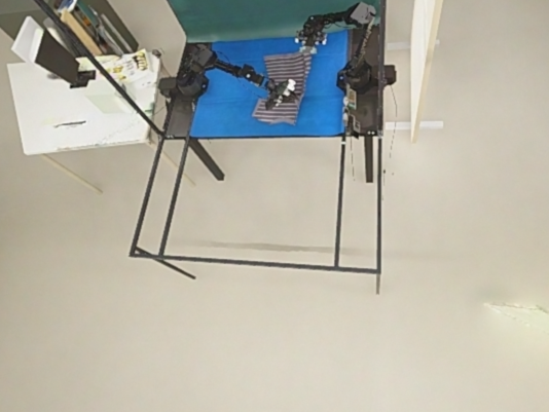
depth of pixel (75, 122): 2.41 meters
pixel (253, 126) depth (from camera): 2.08 meters
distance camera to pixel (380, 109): 1.71 meters
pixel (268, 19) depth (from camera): 2.22 meters
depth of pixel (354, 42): 2.14 meters
